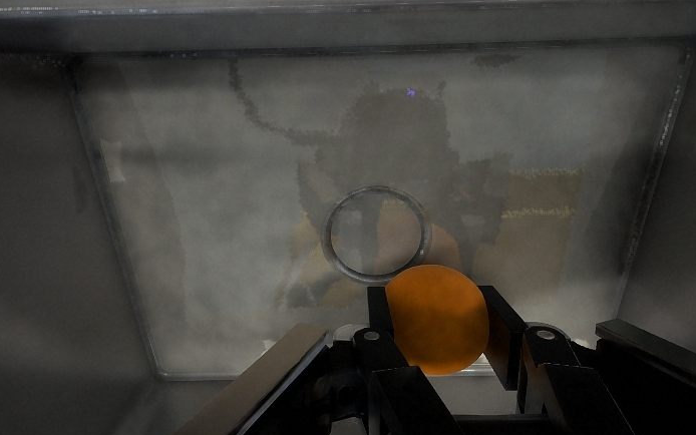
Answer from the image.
(1) Could you estimate how far the spot at pixel (481, 61) is from the camera, in millimeters? Reply in plain English.
Solution: The spot at pixel (481, 61) sits about 139 mm away.
(2) I'd like to know the distance between the spot at pixel (481, 61) and the spot at pixel (622, 200). In millimeters, please. Reply in plain English.
Solution: Around 79 mm, point to point.
(3) Estimate the real-world distance between the spot at pixel (236, 93) and the spot at pixel (160, 51). In millimeters, please. Reply in plain English.
Solution: Approximately 26 mm.
(4) Let me know whether the spot at pixel (192, 137) is farther from the camera than 200 mm.
Solution: no
(5) In this picture, how far from the camera is the spot at pixel (625, 158), in millimeters? Reply in plain English.
Solution: The camera is 152 mm from the spot at pixel (625, 158).
